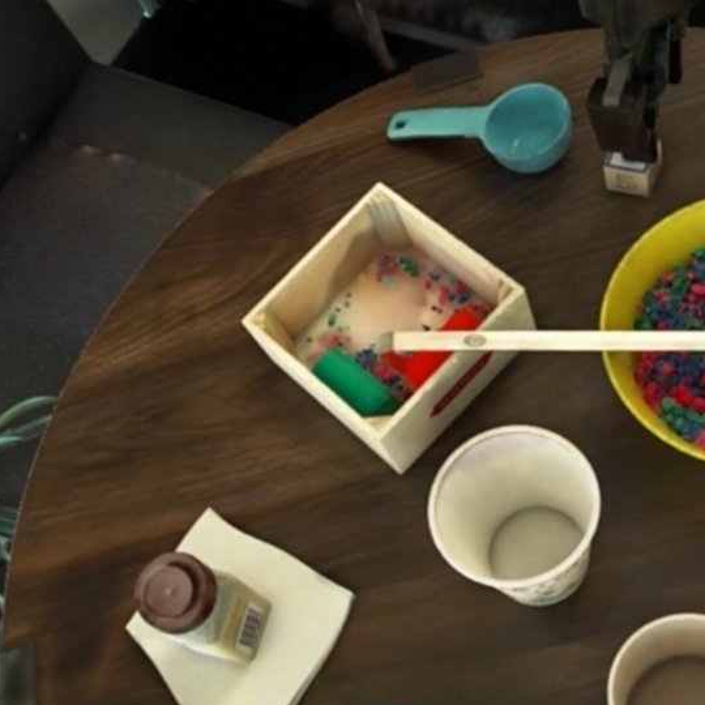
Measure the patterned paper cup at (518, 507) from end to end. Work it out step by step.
Physical span: about 8.8 cm
Endpoints: (483, 583), (554, 433)
Apparent span = sqrt((554 - 483)^2 + (583 - 433)^2) = 166 px
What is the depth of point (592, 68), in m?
0.825
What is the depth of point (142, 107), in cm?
183.1
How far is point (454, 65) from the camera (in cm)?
85.5
